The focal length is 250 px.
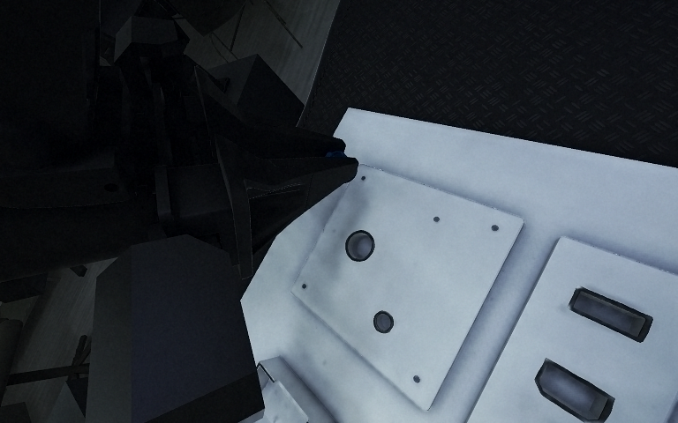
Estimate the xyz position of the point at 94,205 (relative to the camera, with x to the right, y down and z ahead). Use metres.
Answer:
(-0.073, -0.002, 0.076)

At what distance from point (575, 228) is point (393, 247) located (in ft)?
0.300

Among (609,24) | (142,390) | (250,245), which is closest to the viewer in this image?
(142,390)

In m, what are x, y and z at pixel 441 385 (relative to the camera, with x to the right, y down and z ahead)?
(0.054, 0.091, 0.132)

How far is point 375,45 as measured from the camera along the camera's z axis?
247mm

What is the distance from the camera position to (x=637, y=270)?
0.349 feet

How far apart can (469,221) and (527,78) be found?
109 millimetres

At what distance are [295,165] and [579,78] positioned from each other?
0.179 meters

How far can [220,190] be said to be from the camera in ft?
0.268

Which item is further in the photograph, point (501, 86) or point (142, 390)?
point (501, 86)

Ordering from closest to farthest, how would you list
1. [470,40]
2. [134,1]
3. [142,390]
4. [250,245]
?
[142,390]
[250,245]
[470,40]
[134,1]

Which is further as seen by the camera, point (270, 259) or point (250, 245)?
point (270, 259)

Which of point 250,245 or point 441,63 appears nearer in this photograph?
point 250,245

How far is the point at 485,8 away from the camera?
0.199 metres

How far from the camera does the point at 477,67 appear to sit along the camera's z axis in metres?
0.187

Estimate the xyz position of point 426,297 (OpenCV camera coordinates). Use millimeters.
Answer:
(49, 48, 142)

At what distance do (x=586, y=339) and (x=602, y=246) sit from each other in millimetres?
45

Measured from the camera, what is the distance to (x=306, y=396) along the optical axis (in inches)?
6.31

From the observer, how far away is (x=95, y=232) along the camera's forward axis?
0.260 feet

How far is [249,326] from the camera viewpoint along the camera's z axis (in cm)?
20.7

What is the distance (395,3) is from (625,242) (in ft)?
0.882

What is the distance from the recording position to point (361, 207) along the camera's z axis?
18.0cm

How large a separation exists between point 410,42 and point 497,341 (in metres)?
0.239
